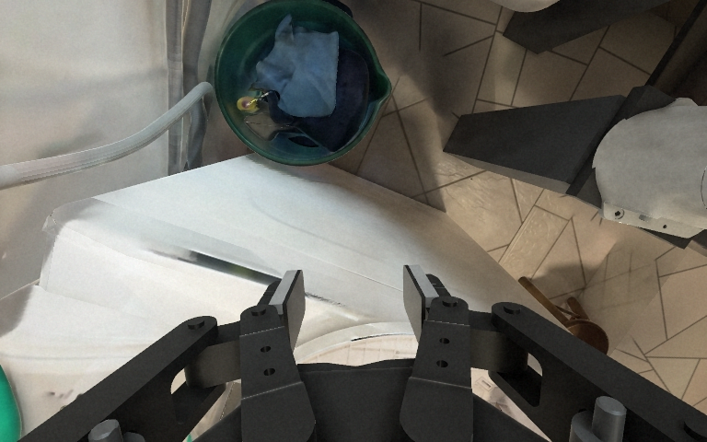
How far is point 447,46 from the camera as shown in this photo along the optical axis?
1104 mm

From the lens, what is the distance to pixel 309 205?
0.597m

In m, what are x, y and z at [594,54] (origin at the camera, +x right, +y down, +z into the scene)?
(0.827, -0.571, 1.111)

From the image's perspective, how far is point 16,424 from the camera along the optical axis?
0.879 ft

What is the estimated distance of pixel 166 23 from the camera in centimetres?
46.6

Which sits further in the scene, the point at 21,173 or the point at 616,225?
the point at 616,225

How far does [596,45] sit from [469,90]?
440 mm

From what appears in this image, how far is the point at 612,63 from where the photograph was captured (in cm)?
111.9

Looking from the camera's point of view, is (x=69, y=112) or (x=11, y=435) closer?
(x=11, y=435)

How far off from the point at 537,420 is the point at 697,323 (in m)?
1.982

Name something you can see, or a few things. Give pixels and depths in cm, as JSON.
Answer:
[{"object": "inlet hose", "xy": [74, 163], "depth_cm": 29.8}, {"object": "light blue cloth", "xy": [296, 81], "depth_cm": 71.5}]

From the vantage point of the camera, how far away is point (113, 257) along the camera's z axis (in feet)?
0.937

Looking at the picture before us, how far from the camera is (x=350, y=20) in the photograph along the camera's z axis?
2.178 feet

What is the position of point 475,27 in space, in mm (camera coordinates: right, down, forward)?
(410, -652, 1088)

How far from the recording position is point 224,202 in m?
0.447

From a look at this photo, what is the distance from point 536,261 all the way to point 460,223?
360 mm

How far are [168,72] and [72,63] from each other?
0.551 ft

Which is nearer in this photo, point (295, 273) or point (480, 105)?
point (295, 273)
